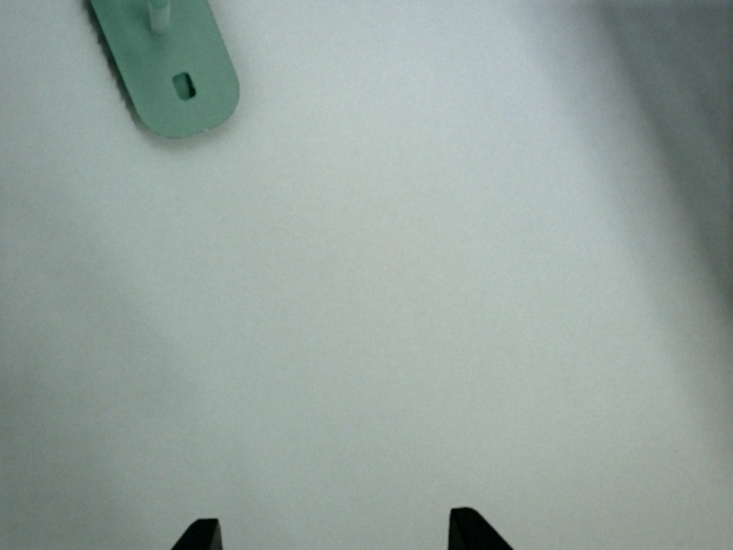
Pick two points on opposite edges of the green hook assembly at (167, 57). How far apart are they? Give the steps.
True size ≈ 2.3 cm
Edge pixels: (121, 76), (221, 36)
Size in the image = sqrt((221 - 121)^2 + (76 - 36)^2) = 108 px
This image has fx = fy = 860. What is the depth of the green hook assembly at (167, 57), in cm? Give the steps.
Depth = focal length * true size / size in the image = 860 * 2.3 / 108 = 18.3 cm
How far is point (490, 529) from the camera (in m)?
0.097
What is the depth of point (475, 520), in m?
0.099
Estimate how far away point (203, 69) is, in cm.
18.6
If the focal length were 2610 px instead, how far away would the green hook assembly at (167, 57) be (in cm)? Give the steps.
Depth = focal length * true size / size in the image = 2610 * 2.3 / 108 = 55.6 cm
